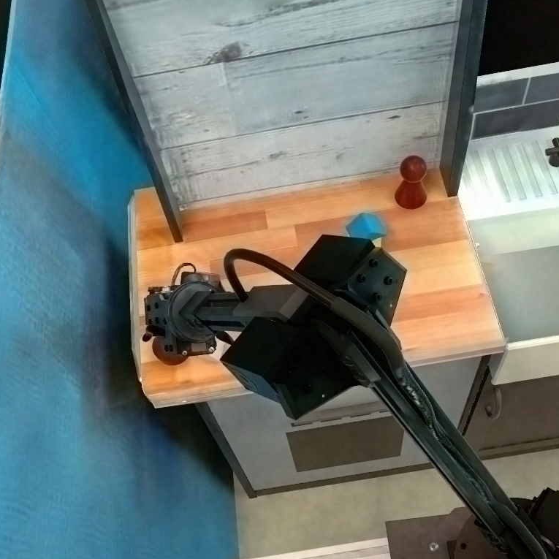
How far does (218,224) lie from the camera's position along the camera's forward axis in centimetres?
90.7

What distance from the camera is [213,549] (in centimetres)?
112.1

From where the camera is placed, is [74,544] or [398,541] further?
[74,544]

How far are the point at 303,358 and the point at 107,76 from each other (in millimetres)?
877

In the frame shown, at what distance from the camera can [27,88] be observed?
87.1cm

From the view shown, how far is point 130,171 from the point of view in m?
1.147

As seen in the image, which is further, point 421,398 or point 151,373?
point 151,373

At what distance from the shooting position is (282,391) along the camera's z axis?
39.1cm

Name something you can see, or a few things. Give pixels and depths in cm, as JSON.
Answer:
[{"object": "blue roof block", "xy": [375, 229], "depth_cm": 81.1}]

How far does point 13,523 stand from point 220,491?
58.9cm

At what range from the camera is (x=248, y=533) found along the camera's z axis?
1.247 m

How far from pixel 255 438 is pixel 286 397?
62.6 cm

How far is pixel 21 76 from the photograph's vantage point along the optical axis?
86.4 cm

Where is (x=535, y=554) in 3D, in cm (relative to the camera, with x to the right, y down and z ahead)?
(17.0, 18.3, 49.4)

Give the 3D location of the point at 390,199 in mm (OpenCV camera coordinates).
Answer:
(135, -97, 901)

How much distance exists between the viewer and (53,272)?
82.8cm

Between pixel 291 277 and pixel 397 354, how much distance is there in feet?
0.224

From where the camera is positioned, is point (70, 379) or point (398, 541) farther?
point (70, 379)
